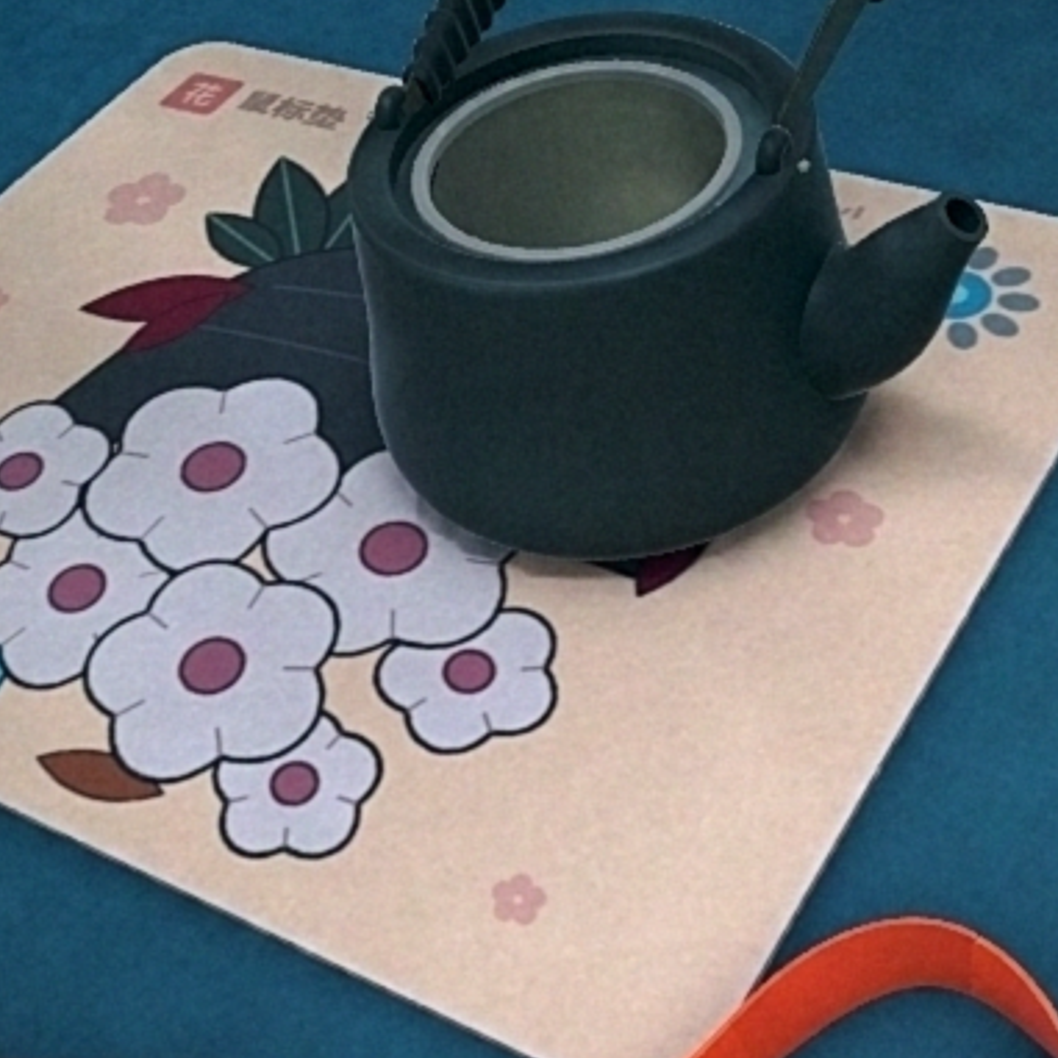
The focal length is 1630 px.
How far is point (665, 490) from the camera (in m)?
0.276
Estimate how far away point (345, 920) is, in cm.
25.4
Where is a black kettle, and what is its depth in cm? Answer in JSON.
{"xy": [595, 431], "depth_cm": 26.8}
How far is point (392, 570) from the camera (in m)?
0.299
